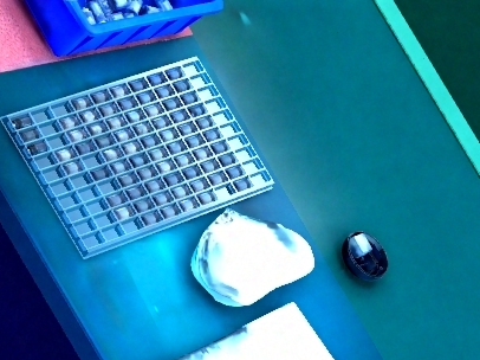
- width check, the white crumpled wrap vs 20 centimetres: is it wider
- no
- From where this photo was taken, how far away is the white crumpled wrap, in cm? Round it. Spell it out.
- three hundred twenty-one centimetres
